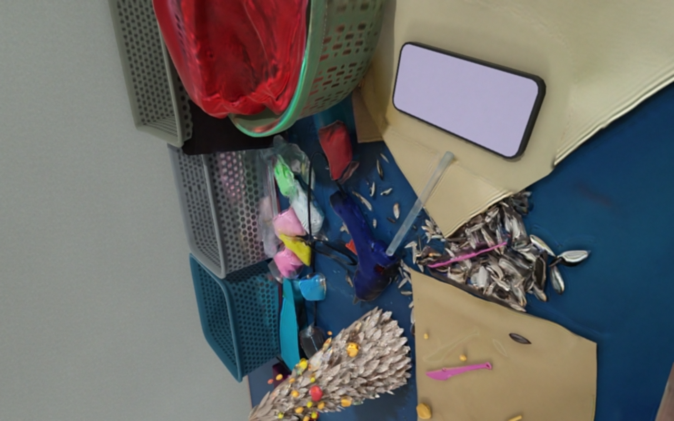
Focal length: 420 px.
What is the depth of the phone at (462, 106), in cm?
34.7
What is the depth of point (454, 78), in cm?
36.1
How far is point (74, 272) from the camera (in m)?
0.83
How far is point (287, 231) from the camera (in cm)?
66.1
